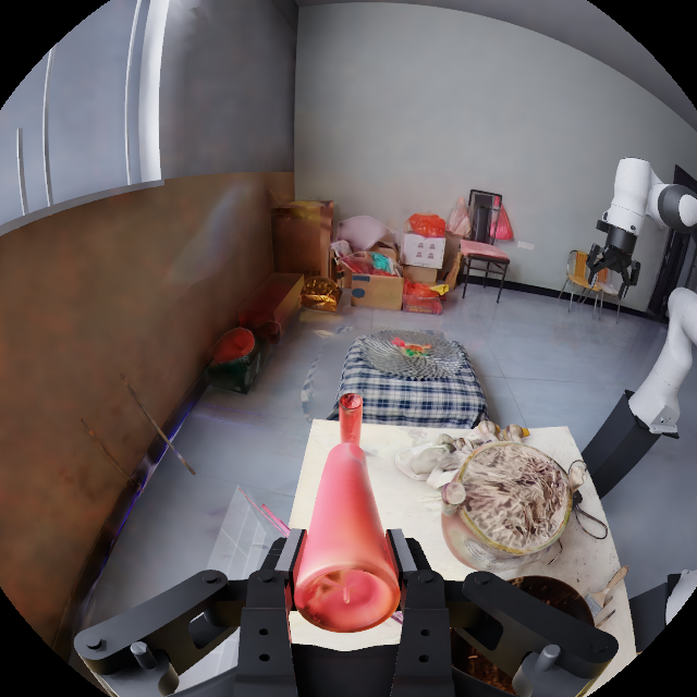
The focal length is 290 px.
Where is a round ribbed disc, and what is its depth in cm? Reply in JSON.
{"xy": [424, 363], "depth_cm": 121.3}
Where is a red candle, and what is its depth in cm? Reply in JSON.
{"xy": [340, 569], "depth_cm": 7.5}
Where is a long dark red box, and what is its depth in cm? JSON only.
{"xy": [277, 291], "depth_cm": 188.9}
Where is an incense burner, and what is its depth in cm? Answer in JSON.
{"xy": [511, 478], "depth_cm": 29.0}
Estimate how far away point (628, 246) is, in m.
0.393
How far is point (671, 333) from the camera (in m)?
0.434
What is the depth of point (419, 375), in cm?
111.8
